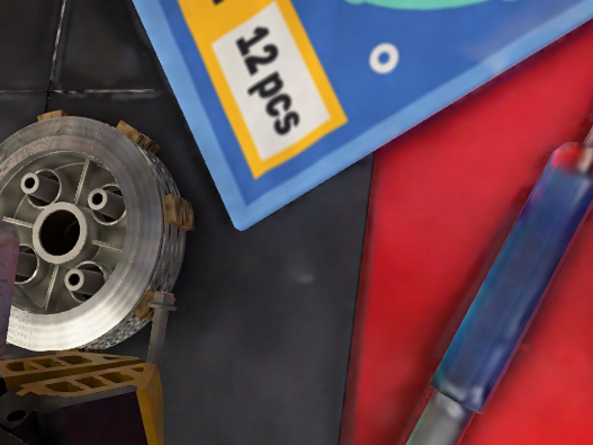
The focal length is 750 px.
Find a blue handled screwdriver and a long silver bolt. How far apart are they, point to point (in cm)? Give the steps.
Blue handled screwdriver: pixel (461, 376), depth ≈ 28.7 cm
Long silver bolt: pixel (160, 323), depth ≈ 30.0 cm
Difference in the image plane ≈ 11.9 cm
Depth difference = 30.0 − 28.7 = 1.3 cm
Total distance = √(difference in the image plane² + depth difference²) = √(11.9² + 1.3²) = 12.0 cm
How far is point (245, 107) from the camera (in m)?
0.348
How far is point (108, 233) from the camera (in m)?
0.352
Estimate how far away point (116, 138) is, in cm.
33.8
